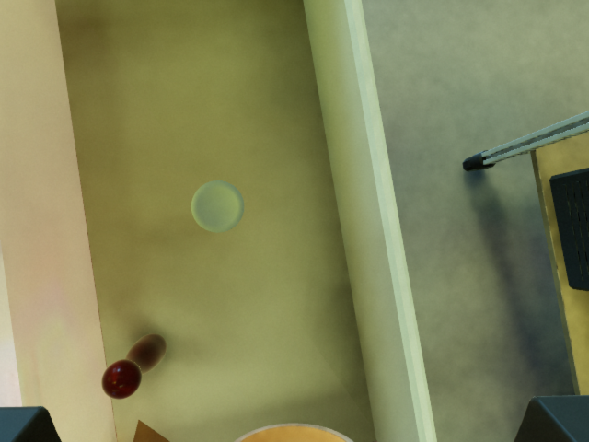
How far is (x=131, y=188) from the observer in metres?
0.27

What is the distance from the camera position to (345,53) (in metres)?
0.21

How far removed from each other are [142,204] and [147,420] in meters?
0.14

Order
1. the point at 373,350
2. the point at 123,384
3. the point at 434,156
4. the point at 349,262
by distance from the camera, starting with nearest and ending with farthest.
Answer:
the point at 123,384
the point at 373,350
the point at 349,262
the point at 434,156

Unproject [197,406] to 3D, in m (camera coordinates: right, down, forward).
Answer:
(-0.061, 0.117, 0.264)

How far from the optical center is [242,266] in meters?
0.27

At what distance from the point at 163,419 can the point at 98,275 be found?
0.10 meters

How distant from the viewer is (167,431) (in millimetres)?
261

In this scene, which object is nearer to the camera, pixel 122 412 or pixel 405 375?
pixel 405 375

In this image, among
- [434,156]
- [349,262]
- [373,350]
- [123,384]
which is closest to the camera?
[123,384]

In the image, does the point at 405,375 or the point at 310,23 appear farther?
the point at 310,23

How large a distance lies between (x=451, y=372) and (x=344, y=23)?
0.70 m

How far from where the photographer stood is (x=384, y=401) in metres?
0.24

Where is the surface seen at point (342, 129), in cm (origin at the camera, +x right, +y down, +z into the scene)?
(2.7, -5.1, 23.4)

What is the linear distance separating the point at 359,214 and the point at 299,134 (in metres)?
0.08

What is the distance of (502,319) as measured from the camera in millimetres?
753

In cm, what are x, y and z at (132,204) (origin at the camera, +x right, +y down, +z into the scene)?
(-10.4, -1.0, 26.6)

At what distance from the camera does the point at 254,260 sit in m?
0.27

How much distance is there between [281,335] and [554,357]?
0.71 meters

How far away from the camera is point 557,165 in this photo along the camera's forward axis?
594mm

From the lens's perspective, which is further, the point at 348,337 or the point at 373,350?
the point at 348,337

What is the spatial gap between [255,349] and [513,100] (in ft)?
2.42

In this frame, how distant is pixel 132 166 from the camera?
26.8cm
